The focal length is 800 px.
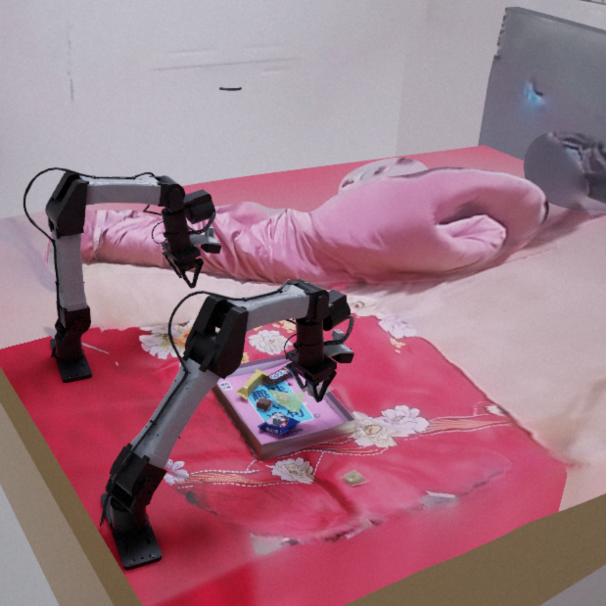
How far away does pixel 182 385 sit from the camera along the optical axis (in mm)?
1443

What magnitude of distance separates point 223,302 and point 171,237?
1.769ft

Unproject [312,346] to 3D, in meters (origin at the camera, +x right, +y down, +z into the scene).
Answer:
(0.020, 0.089, 1.662)

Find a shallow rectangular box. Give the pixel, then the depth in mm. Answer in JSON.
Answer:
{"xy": [278, 448], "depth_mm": 1695}

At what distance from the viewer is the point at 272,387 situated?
1913 mm

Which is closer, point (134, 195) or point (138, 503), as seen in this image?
point (138, 503)

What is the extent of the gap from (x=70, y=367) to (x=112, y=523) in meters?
0.564

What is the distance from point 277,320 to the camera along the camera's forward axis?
154.5 centimetres

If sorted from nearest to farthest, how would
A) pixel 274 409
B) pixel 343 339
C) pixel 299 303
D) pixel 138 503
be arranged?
pixel 138 503, pixel 299 303, pixel 343 339, pixel 274 409

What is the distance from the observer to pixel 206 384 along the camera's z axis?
145.2 centimetres

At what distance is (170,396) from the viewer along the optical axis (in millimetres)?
1437

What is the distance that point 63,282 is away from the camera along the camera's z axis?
1.860 m

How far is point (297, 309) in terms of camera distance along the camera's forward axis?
1.568 metres

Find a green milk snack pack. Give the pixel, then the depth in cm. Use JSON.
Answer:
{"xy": [294, 405], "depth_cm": 183.8}

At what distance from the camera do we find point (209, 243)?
2007 millimetres

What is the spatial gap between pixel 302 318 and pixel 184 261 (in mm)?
454

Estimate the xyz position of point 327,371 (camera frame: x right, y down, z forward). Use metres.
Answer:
(0.051, 0.144, 1.685)

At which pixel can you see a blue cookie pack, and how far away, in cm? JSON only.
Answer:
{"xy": [276, 428], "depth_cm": 173.8}

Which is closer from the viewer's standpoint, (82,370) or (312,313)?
(312,313)
